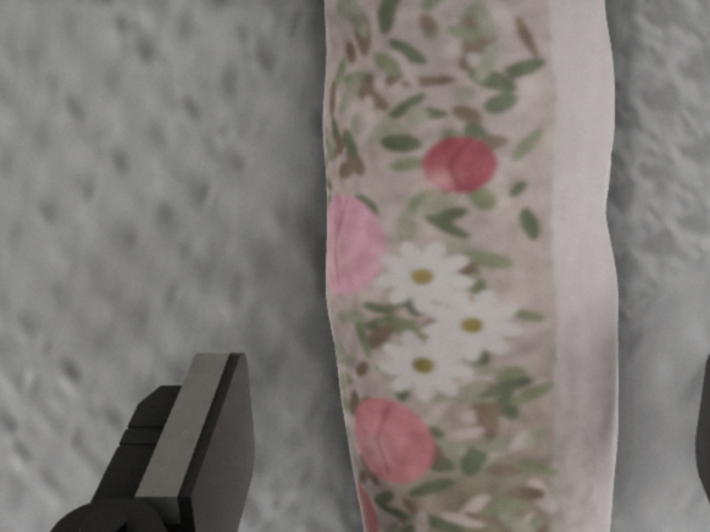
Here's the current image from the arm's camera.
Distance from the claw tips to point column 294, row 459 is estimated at 4.1 cm.
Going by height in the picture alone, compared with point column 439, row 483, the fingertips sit higher.
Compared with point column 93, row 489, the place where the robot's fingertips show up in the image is higher.
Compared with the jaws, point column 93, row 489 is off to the left.
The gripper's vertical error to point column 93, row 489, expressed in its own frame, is 2.8 cm down.
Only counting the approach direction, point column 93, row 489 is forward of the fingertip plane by 1.4 cm.
